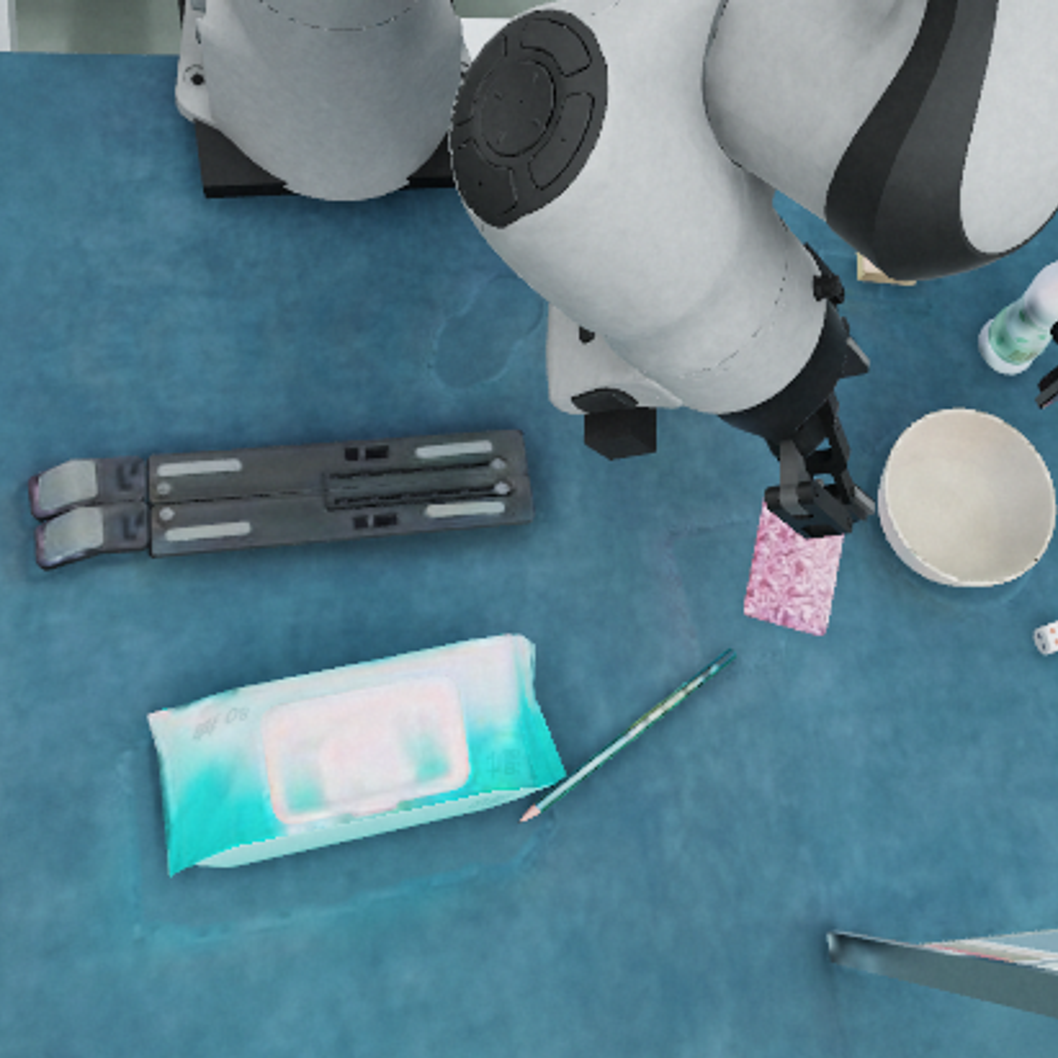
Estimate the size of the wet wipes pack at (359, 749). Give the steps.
Real span ≈ 20.6 cm
Edge pixels: (162, 794), (540, 708)
Span in the image = √((540 - 162)² + (794 - 708)²) = 388 px
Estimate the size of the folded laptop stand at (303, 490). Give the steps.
Real span ≈ 27.6 cm
Edge pixels: (36, 517), (527, 469)
Span in the image = √((527 - 36)² + (517 - 469)²) = 493 px
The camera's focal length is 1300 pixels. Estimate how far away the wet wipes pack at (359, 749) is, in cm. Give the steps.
Distance = focal length · real span / span in the image = 1300 · 20.6 / 388 = 69.0 cm
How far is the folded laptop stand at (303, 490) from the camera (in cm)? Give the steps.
Distance = focal length · real span / span in the image = 1300 · 27.6 / 493 = 72.8 cm
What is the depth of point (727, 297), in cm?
50.1
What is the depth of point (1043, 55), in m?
0.397
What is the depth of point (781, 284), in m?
0.520
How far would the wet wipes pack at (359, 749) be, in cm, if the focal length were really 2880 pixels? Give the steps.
Distance = focal length · real span / span in the image = 2880 · 20.6 / 388 = 152.9 cm
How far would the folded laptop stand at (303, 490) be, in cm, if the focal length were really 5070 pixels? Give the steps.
Distance = focal length · real span / span in the image = 5070 · 27.6 / 493 = 283.8 cm
